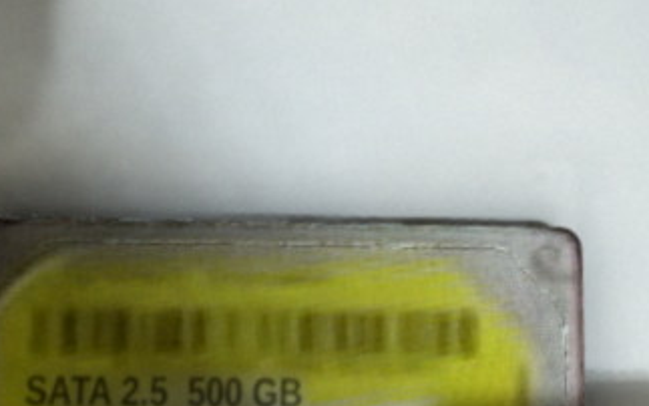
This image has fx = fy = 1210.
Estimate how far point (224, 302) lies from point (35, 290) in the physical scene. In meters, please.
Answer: 0.020 metres
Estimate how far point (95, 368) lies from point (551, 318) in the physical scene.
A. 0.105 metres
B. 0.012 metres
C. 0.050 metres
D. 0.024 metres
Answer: C.
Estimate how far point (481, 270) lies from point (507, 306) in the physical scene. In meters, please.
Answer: 0.005 metres
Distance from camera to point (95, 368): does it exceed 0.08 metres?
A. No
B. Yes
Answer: B.
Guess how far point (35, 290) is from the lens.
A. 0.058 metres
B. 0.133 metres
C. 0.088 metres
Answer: B.
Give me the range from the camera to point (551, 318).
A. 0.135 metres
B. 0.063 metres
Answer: A.
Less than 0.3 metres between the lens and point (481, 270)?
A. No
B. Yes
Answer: B.
